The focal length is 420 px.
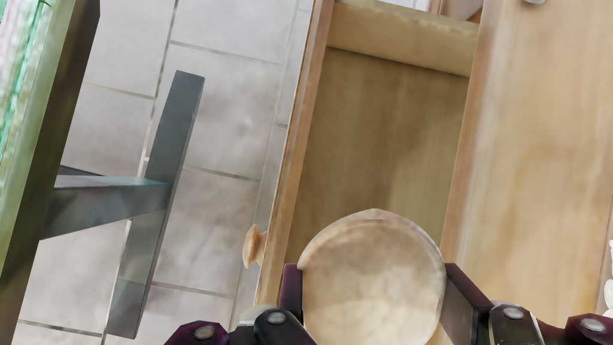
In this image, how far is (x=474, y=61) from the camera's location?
0.28 m

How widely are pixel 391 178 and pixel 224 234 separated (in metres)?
0.70

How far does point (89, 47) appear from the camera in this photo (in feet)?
1.48

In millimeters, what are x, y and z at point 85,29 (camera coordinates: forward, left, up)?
(433, 227, 147)

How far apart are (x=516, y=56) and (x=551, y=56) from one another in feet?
0.07

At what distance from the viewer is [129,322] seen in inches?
37.45

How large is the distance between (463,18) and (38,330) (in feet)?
3.92

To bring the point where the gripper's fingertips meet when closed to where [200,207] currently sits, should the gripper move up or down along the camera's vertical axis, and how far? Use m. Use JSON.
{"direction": "down", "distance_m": 0.049}

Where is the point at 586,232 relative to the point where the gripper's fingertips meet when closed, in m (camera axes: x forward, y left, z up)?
(0.091, -0.147, 0.007)

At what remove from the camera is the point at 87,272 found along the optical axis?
1.08m

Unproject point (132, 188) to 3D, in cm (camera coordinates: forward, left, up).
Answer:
(71.1, 29.3, -2.8)

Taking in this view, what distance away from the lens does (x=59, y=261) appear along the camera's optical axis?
108.1 centimetres

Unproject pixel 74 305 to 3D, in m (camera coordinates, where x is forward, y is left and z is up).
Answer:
(1.080, 0.594, -0.340)

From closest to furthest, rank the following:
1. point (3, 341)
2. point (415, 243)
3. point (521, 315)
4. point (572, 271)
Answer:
point (521, 315) < point (415, 243) < point (572, 271) < point (3, 341)

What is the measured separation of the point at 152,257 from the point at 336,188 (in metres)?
0.61

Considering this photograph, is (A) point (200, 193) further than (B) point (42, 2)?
Yes

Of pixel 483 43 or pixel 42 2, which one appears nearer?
pixel 483 43

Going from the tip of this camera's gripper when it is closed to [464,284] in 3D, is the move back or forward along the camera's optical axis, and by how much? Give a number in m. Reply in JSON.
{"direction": "back", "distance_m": 0.024}

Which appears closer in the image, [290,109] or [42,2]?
[42,2]

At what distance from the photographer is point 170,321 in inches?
42.97

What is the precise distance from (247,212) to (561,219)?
0.91 metres

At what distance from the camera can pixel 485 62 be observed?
269 mm

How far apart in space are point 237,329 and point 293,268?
36 millimetres

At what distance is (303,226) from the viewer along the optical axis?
488 mm

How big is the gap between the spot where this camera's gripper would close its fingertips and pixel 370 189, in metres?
0.34

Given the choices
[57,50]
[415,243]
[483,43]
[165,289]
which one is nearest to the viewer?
[415,243]

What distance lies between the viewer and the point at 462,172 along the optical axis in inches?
10.66
